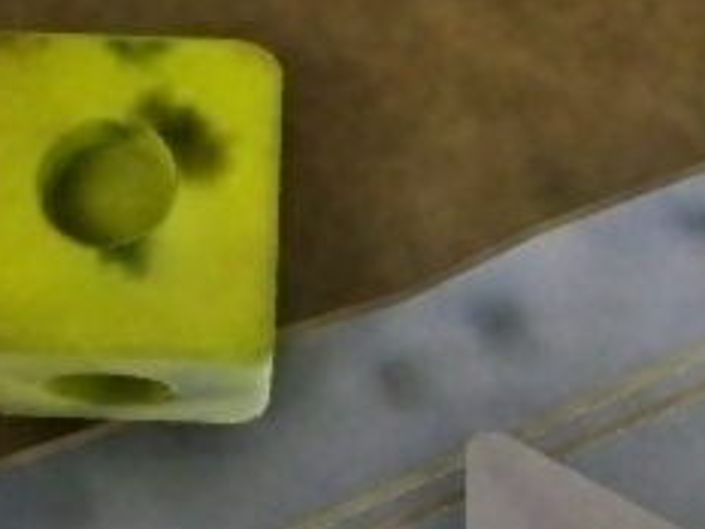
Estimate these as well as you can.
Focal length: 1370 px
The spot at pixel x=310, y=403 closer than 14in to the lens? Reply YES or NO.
YES
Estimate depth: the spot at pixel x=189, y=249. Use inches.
about 5.4in
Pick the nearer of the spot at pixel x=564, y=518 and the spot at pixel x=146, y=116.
the spot at pixel x=564, y=518
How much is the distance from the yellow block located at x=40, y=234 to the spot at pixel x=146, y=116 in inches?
about 0.7in
